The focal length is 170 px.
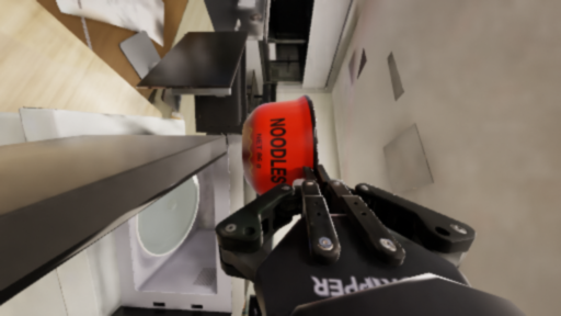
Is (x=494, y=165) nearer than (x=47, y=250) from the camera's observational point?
No

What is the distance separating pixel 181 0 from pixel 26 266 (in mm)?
1630

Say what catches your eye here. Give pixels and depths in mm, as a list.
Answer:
- instant noodle bowl [288,123]: 166 mm
- black monitor [192,59]: 765 mm

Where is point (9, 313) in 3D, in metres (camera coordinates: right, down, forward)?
(-0.531, 0.304, 0.328)

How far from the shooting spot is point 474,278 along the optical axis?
1.135 meters

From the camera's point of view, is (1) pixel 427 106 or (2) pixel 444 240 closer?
(2) pixel 444 240

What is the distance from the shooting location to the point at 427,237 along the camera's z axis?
0.268ft

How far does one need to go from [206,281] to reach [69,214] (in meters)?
0.391

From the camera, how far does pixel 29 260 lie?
2.68 inches

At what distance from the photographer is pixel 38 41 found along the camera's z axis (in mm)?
451

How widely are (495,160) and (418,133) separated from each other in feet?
2.142

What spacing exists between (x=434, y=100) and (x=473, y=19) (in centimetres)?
55.2

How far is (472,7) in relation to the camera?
3.871 ft

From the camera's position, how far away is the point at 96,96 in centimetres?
59.0

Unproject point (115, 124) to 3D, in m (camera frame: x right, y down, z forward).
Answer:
(-0.340, -0.069, 0.345)

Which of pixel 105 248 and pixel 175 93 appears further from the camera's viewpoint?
pixel 175 93

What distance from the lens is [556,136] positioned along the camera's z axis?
0.807 metres

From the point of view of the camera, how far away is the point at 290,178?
0.546 ft
